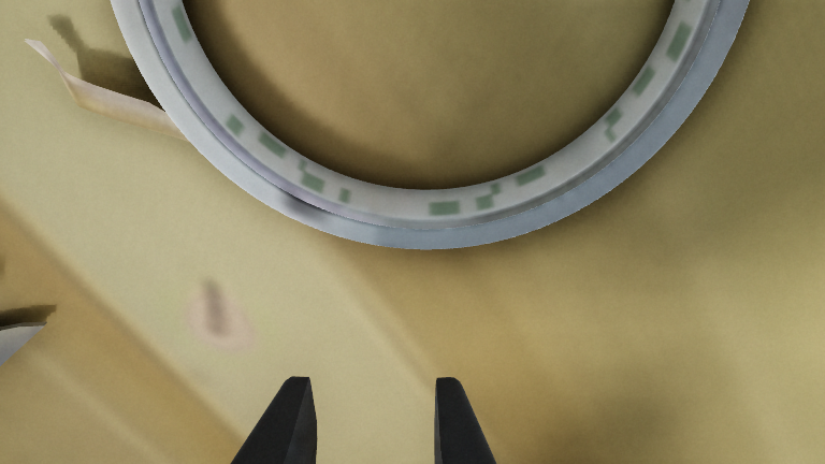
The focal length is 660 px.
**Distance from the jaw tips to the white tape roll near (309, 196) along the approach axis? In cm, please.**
2.7

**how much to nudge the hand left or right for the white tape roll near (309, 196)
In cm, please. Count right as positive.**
-1.1

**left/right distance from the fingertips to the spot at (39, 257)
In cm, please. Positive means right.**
-6.8

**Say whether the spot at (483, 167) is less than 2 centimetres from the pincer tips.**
no

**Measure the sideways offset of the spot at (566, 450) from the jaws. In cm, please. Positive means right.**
4.2

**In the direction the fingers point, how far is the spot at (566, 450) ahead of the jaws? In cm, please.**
2.6

